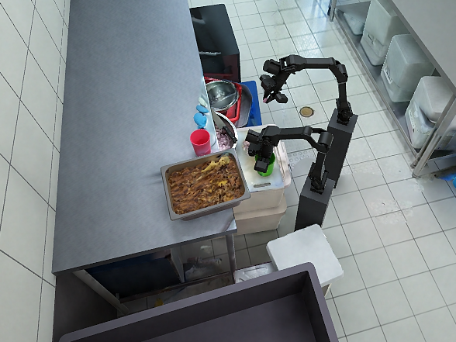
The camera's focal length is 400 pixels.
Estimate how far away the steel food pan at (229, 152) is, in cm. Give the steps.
Physical size ≈ 32.3 cm
Edges: (166, 195), (244, 175)
Size in pixels = √((244 - 166)² + (195 - 175)²) = 81 px
Distance from the camera = focal length × physical size / size in pixels = 400 × 32.3 / 81 = 159.5 cm
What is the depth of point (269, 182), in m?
1.955
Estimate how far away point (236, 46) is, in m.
2.386
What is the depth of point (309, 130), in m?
1.634
